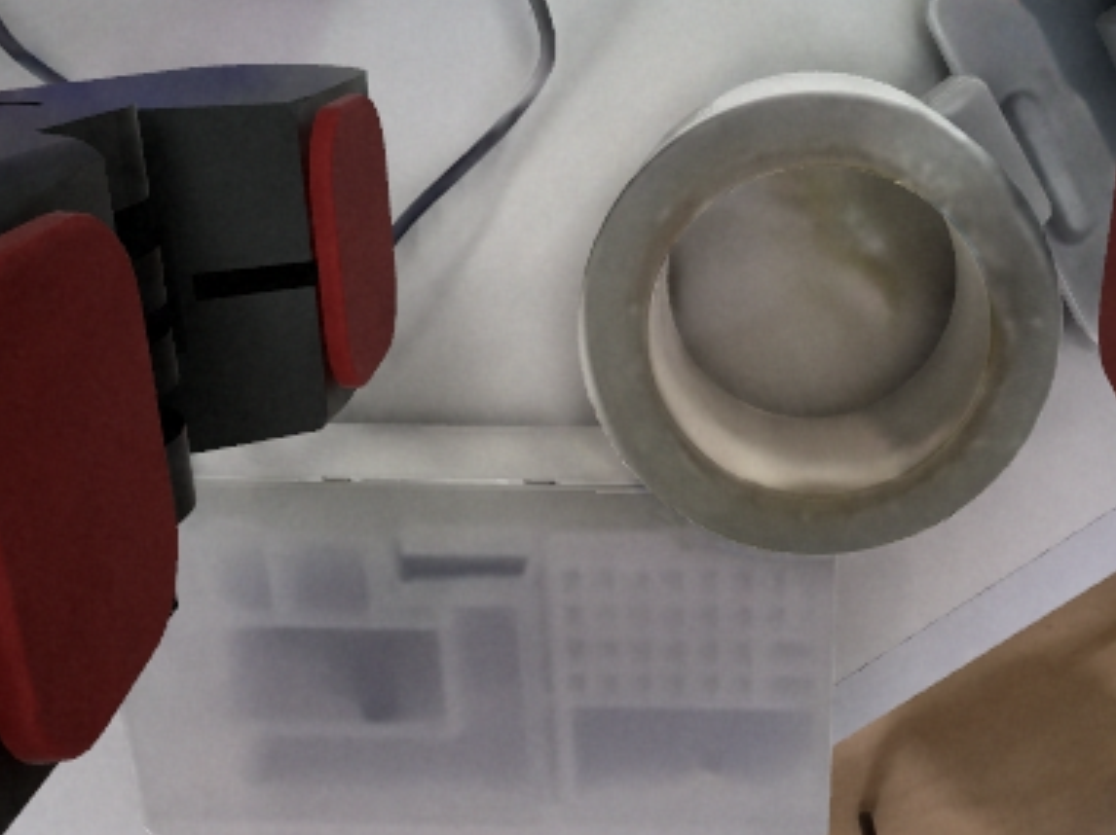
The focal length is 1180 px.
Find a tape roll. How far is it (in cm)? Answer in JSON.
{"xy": [1015, 331], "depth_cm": 25.3}
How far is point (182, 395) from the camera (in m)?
0.129
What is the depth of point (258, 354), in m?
0.132
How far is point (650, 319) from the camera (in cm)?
26.1
